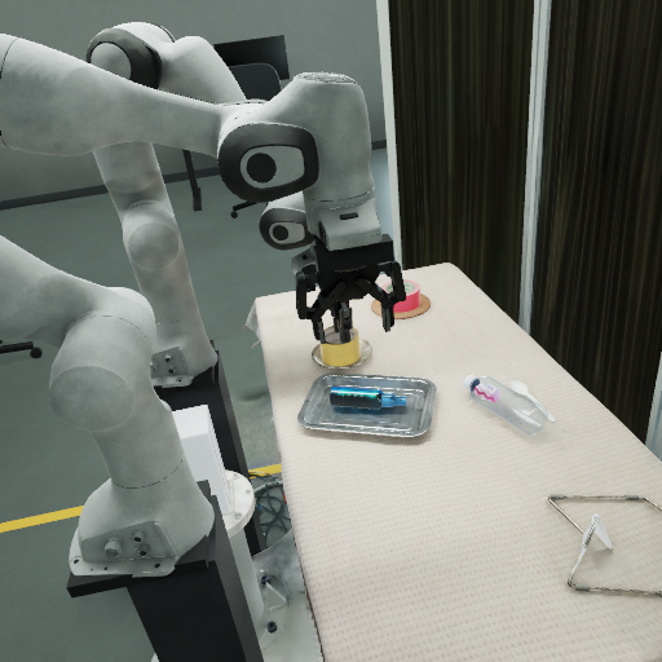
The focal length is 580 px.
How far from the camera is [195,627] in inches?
37.62

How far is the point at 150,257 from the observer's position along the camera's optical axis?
3.609 feet

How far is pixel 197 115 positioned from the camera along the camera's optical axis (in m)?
0.709

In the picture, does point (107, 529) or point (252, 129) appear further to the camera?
point (107, 529)

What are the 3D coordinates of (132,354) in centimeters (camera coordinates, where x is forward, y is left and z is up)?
(70.4, 24.2, -2.9)

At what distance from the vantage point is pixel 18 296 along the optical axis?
66.7 cm

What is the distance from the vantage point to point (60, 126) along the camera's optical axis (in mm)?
584

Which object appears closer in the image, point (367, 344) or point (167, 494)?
point (167, 494)

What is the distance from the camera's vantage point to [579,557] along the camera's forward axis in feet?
2.578

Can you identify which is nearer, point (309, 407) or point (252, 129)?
point (252, 129)

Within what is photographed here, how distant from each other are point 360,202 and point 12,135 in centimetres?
37.0

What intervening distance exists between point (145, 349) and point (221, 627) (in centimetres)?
52.3

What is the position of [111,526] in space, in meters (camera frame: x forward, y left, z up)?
(0.841, 0.319, -0.285)

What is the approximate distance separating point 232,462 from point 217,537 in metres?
0.494

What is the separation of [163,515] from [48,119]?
1.793ft

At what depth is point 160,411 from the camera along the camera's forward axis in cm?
78.5

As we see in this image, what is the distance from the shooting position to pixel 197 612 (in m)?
0.938
